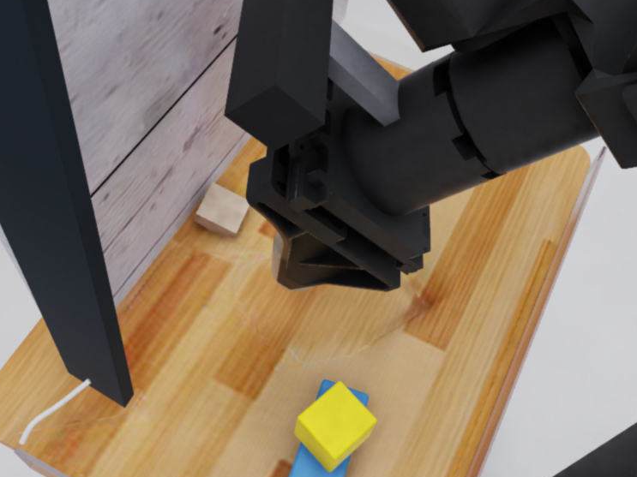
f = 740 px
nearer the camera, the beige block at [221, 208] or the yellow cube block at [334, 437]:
the yellow cube block
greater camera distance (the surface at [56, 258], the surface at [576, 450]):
the surface at [576, 450]
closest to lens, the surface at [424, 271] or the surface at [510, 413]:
the surface at [424, 271]
